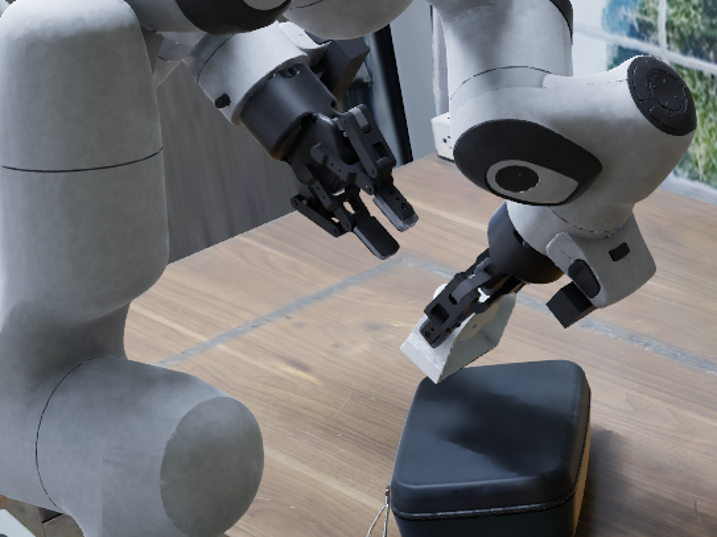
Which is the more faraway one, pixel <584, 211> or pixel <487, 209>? Pixel <487, 209>
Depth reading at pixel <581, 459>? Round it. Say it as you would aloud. Two hundred forty centimetres
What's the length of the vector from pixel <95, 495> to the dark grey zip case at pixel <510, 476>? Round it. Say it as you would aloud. Fifty-nine centimetres
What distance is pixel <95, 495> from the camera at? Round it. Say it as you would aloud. One hundred eighty-three centimetres
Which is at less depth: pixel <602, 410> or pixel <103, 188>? Pixel <103, 188>
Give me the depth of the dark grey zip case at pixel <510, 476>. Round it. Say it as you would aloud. Two hundred thirty-five centimetres
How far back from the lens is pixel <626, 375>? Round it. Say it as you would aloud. Two hundred sixty-six centimetres
